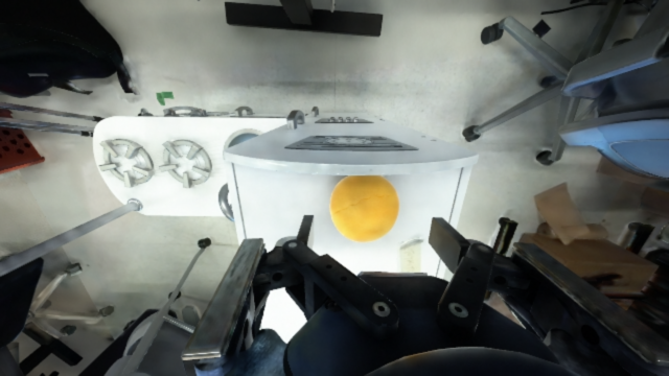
which nearer pixel (224,335) vs pixel (481,80):
Pixel (224,335)
pixel (410,260) ↔ pixel (481,80) distance:
101.6 centimeters
closest to lens, pixel (410,260) or the yellow ball seen at (361,205):
The yellow ball seen at (361,205)
